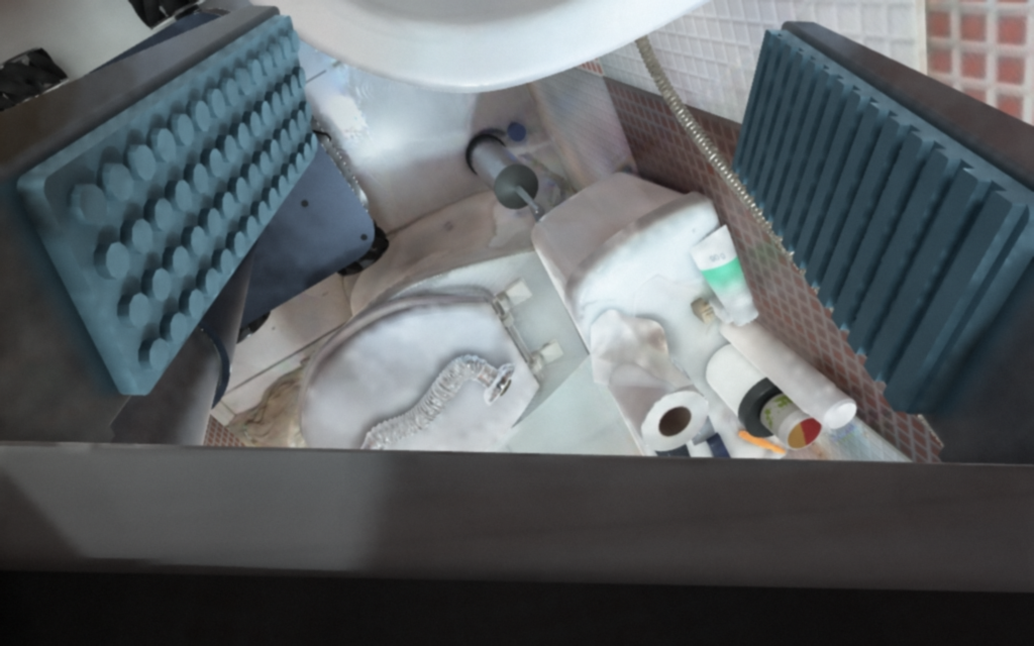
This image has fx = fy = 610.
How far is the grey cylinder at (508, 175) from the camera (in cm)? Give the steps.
True span: about 8.6 cm
Edges: (492, 192), (522, 162)
Span in the image = sqrt((522 - 492)^2 + (192 - 162)^2) = 42 px
Depth = focal length * true span / span in the image = 610 * 8.6 / 42 = 124.9 cm
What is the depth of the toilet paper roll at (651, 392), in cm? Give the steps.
True span: about 19.4 cm
Edges: (602, 313), (683, 444)
Span in the image = sqrt((683 - 602)^2 + (444 - 313)^2) = 154 px
Depth = focal length * true span / span in the image = 610 * 19.4 / 154 = 76.8 cm
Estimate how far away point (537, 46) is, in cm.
30.7
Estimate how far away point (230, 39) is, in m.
0.077
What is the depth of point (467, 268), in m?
1.087
